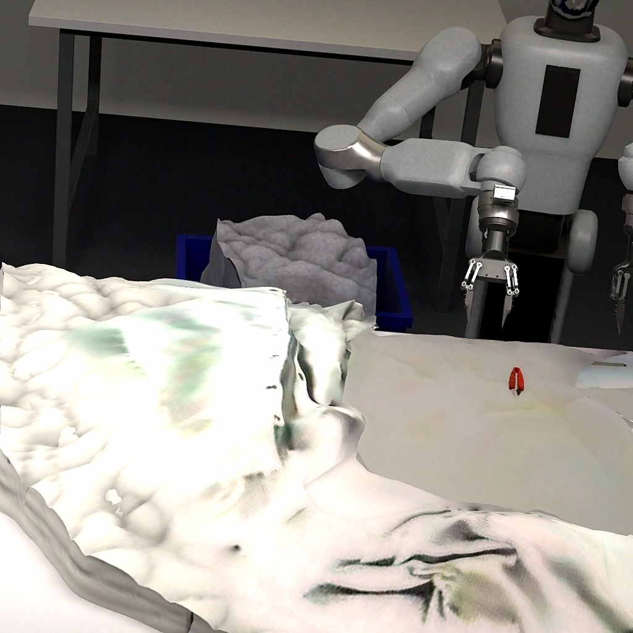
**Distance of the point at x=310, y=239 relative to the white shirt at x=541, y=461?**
1.69 metres

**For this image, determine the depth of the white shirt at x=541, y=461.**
2.85 metres

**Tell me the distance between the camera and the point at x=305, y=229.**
4.48 metres

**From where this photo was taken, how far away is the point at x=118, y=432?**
2.70 metres

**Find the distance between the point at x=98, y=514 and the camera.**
2.52 metres

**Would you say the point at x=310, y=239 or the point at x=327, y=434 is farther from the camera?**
The point at x=310, y=239

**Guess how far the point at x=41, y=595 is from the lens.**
2.43 metres

